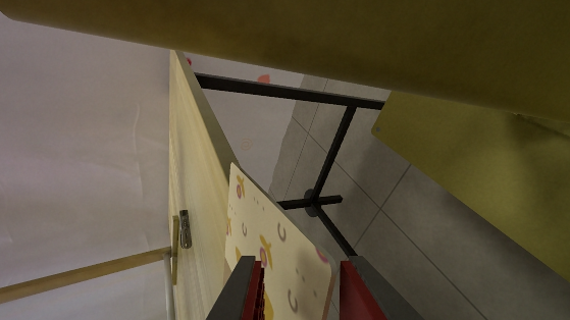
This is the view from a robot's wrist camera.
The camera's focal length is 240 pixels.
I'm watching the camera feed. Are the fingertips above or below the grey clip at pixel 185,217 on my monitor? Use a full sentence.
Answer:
In the image, the fingertips are below the grey clip at pixel 185,217.
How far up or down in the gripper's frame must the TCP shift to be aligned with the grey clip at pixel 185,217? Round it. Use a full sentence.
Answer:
The TCP, moving up or down in the gripper's own frame to center on the grey clip at pixel 185,217, needs to go 2 in down.
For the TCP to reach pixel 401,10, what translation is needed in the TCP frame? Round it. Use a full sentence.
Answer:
Your fingertips get to pixel 401,10 if you move the hand 1 in right, 4 in up and 1 in forward.
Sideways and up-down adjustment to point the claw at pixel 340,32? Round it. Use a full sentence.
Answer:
In the plane perpendicular to the gripper's axis, the tool must move to align with pixel 340,32 by 0 in right and 3 in up.
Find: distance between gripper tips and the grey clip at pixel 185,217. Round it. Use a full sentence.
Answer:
The gap between the jaw tips and the grey clip is about 12 in.
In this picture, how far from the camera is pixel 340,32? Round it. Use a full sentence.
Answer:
In this image, the depth of pixel 340,32 is roughly 3 in.
